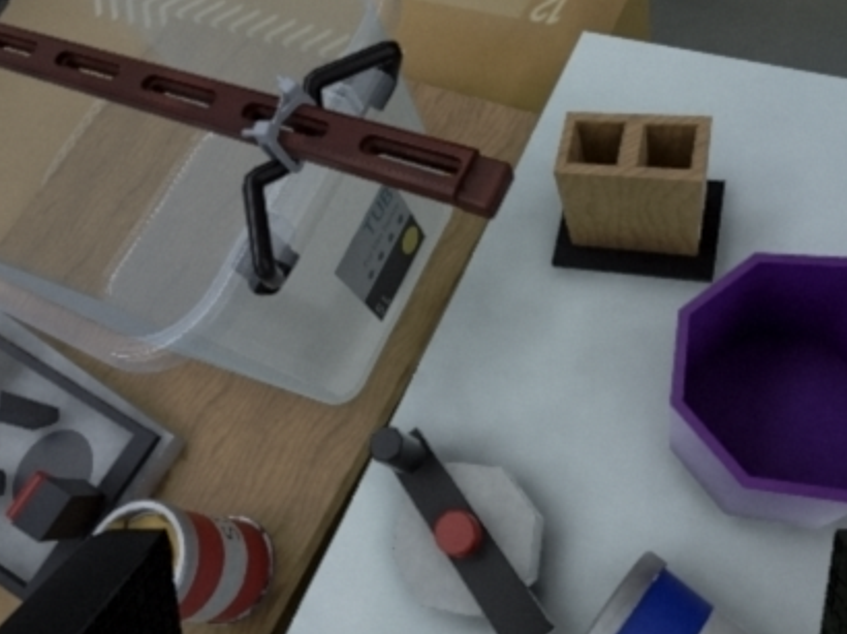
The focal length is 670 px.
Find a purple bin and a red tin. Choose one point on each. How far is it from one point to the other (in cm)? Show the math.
Purple bin: pixel (804, 366), depth ≈ 29.4 cm
Red tin: pixel (232, 587), depth ≈ 31.6 cm
Gap in the image plane ≈ 28.0 cm
Depth gap = 31.6 - 29.4 = 2.2 cm
Straight-line distance = √(gap in the image plane² + depth gap²) = √(28.0² + 2.2²) = 28.1 cm
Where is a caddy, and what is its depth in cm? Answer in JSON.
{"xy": [610, 211], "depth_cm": 30.7}
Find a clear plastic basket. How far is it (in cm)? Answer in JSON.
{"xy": [162, 224], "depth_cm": 45.5}
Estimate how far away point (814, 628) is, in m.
0.262
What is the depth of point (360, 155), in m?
0.210
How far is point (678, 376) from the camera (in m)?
0.235
